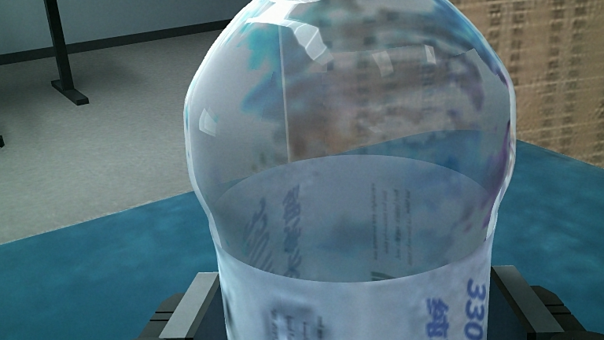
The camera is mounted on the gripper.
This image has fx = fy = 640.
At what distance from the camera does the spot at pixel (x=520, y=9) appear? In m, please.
0.583 meters
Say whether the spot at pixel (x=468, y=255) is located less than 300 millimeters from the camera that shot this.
yep
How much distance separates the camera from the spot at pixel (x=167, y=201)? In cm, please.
41.9 centimeters
